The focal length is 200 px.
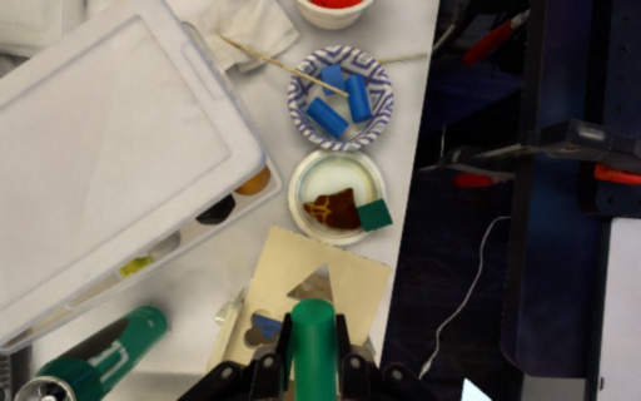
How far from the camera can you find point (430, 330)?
1106mm

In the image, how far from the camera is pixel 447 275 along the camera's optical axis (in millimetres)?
1104

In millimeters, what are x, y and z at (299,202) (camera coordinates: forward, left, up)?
(303, 32, -3)

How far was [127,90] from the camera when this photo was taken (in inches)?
7.15

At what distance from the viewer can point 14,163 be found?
0.595ft

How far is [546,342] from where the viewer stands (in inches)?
7.02

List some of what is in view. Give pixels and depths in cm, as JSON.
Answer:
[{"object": "green cylinder", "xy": [319, 312], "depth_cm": 13.0}, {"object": "blue cylinder", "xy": [333, 125], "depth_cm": 28.3}, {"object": "plate", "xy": [308, 177], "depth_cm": 30.9}, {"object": "white bowl", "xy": [316, 16], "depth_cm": 27.3}, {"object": "brown slab", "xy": [333, 204], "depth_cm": 30.0}]

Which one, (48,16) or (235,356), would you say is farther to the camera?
(48,16)

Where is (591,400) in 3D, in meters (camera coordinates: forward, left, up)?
(0.177, -0.244, -0.180)

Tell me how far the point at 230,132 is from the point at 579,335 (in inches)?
14.47

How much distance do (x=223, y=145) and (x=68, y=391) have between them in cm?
27.4

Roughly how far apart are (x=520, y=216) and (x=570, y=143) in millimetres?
74

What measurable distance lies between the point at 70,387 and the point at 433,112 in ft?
4.63

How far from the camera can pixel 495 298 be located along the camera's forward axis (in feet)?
3.67

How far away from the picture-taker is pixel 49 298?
0.18 meters

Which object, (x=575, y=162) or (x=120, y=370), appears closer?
(x=575, y=162)

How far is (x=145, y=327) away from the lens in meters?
0.27

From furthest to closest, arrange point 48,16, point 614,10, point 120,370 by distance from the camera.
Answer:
point 48,16 → point 120,370 → point 614,10
